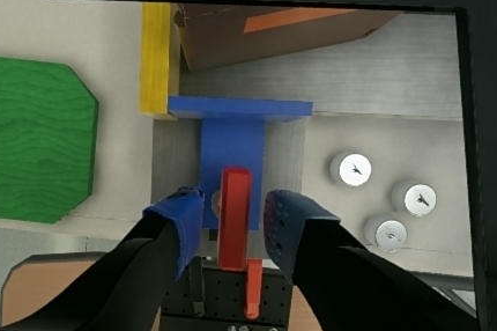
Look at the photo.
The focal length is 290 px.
Input: How much more must the gripper move forward for its fingers to be level with the metal weight at (351, 167)?
Output: 82 millimeters
Input: For alignment with the metal weight at (351, 167), would you move the gripper left or right?
Output: right
Input: Along the hand's own axes, what displacement gets it to pixel (425, 109)?
Output: 109 millimeters right / 26 millimeters up / 54 millimeters forward
Input: Vertical offset of pixel (369, 76) w.r.t. gripper axis, end-effector frame.
Output: 42 millimeters up
Input: Does pixel (369, 76) lie on the left-hand or right-hand side of the gripper?
Output: right
Input: Ignoring left-right and up-down, how far ahead of the fingers along the gripper's pointing direction is pixel (369, 76)?
Output: 61 millimeters
